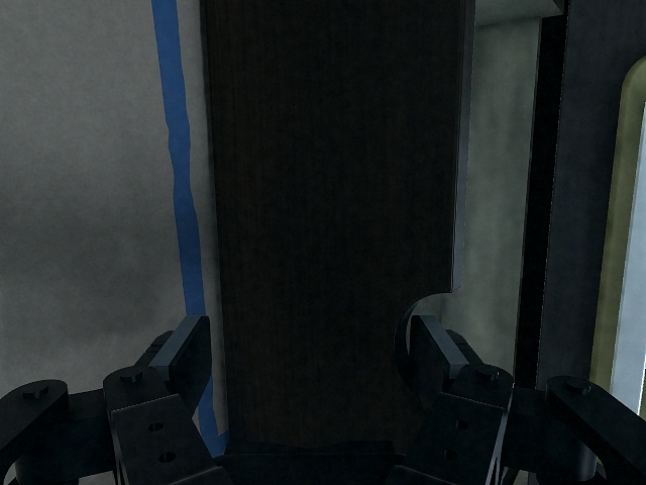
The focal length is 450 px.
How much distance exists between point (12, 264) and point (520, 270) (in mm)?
320

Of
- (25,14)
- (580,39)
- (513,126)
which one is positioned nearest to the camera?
(25,14)

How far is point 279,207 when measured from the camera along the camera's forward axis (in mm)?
170

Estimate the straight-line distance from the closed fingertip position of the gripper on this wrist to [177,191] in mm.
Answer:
82

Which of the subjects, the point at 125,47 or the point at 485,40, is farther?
the point at 485,40

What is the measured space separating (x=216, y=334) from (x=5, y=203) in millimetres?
100

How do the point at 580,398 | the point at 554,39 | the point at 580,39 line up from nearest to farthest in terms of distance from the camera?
1. the point at 580,398
2. the point at 580,39
3. the point at 554,39

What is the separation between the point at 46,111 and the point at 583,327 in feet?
0.834

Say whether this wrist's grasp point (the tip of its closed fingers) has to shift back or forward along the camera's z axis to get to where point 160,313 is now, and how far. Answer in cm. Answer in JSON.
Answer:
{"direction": "forward", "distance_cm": 2.9}

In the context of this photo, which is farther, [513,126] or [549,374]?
[513,126]

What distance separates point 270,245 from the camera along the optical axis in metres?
0.176

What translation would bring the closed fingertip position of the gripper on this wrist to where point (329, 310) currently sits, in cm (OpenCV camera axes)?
(0.6, -0.9, 1.2)

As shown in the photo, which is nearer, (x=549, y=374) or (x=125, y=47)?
(x=125, y=47)

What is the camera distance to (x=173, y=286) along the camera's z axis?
18.4 centimetres

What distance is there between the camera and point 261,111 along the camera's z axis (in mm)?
167

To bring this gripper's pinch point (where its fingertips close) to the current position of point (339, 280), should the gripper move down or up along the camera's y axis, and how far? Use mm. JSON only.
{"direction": "up", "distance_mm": 20}

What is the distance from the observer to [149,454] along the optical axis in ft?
0.233

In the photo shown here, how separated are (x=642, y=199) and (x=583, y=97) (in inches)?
2.49

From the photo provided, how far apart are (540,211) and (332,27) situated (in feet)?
1.305

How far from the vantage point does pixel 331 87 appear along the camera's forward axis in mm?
147

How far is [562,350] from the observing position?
9.53 inches

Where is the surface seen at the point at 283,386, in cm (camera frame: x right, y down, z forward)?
(-1.6, 5.9, 18.5)

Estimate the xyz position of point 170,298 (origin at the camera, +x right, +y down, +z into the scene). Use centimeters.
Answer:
(-6.2, 2.3, 18.3)

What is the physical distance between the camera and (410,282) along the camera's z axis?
0.142m

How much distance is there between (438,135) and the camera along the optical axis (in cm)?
12.9

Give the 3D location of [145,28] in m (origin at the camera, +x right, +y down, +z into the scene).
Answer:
(-0.064, -0.077, 0.162)

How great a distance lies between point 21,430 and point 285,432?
0.120 metres
